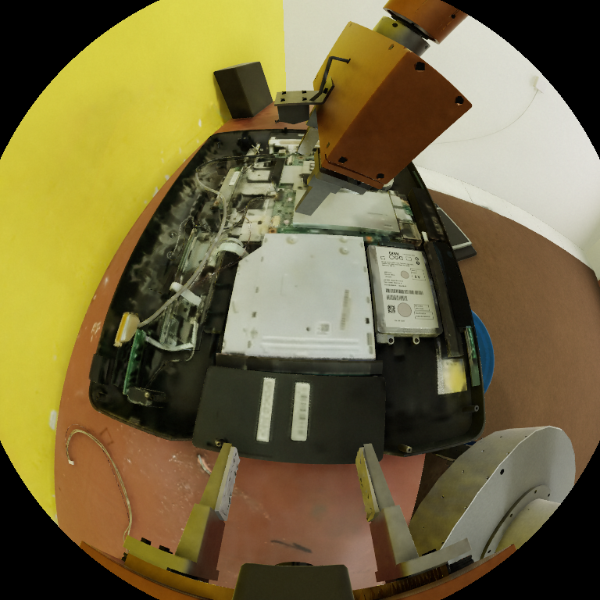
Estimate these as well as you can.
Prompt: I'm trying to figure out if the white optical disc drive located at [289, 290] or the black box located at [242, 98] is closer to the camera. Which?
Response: the white optical disc drive

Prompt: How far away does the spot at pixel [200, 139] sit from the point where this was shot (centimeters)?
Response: approx. 43.1 cm

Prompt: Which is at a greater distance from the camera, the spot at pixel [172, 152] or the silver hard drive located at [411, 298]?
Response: the spot at pixel [172, 152]

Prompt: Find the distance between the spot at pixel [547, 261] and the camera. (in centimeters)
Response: approx. 88.0 cm

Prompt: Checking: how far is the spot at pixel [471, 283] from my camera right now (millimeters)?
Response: approx. 794 mm

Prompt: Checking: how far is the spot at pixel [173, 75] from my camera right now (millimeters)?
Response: approx. 247 mm

